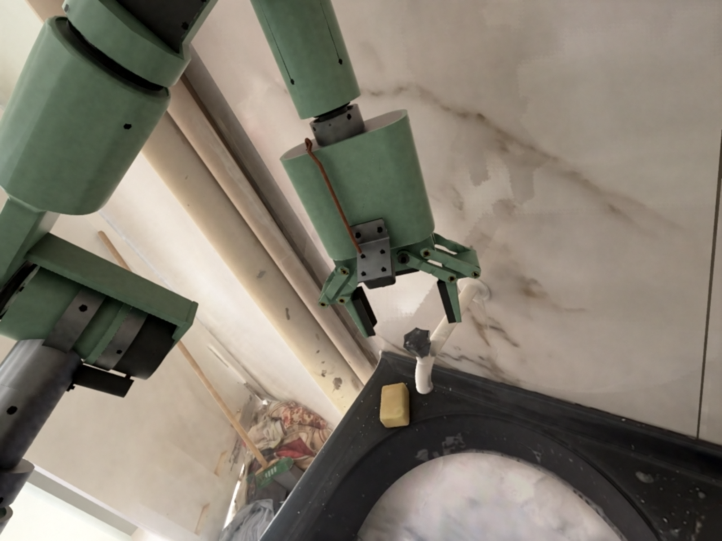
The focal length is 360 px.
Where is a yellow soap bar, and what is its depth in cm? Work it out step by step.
Pixel: (388, 409)
Edges: (394, 384), (395, 426)
Apparent span = √((395 − 394)² + (426 − 384)²) = 42 px
True span ≈ 7.4 cm
Depth = focal length × true span / apparent span = 360 × 7.4 / 42 = 63.4 cm
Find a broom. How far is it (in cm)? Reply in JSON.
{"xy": [223, 406], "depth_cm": 150.8}
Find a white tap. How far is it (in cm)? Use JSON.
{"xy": [424, 375], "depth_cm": 38.7}
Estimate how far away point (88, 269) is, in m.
0.266
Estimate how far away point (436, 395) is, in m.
0.655
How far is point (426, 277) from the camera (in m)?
0.508
